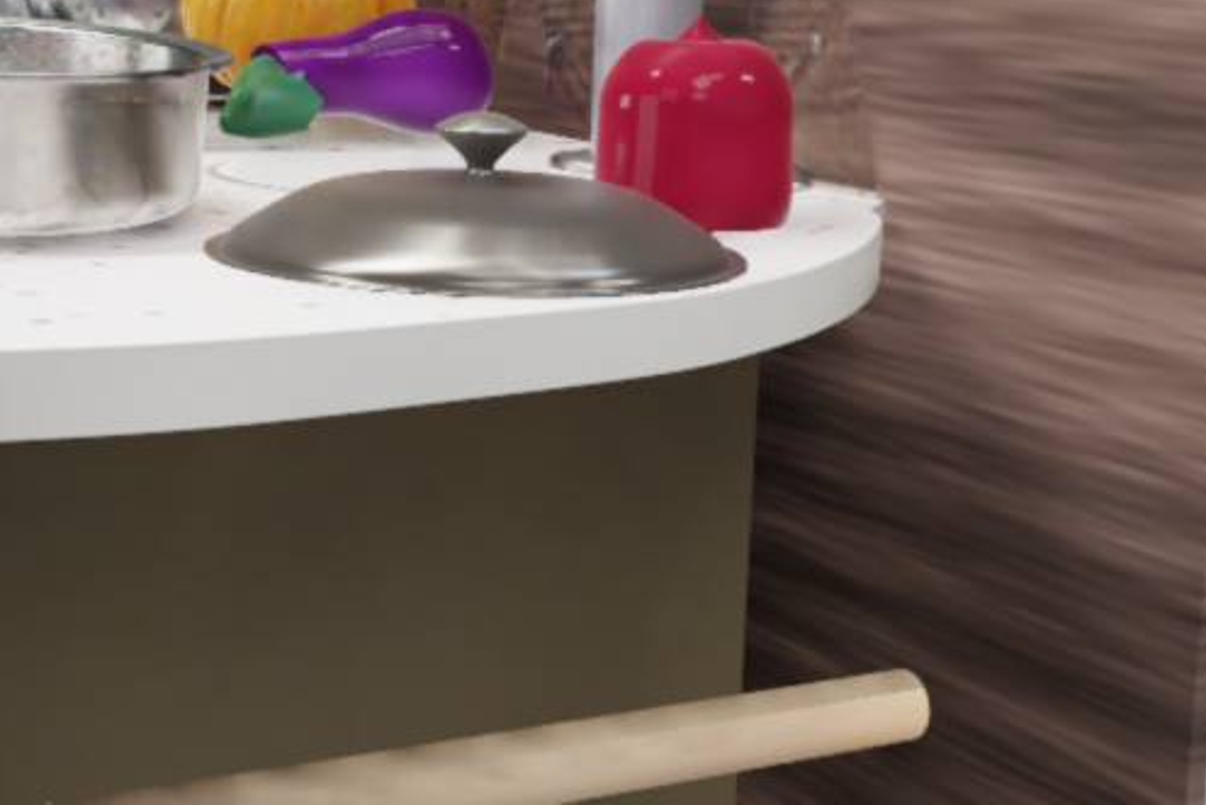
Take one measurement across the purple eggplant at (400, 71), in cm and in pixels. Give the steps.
Real size ≈ 6.7 cm
Edges: (238, 74), (493, 70)
Size in pixels = √((493 − 238)² + (74 − 70)²) = 255 px
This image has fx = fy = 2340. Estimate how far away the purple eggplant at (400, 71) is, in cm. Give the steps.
Depth = focal length × real size / size in pixels = 2340 × 6.7 / 255 = 61.5 cm
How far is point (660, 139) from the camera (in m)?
0.449
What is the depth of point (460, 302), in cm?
35.5
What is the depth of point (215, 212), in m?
0.446
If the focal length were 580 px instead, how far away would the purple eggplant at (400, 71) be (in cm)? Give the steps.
Depth = focal length × real size / size in pixels = 580 × 6.7 / 255 = 15.2 cm
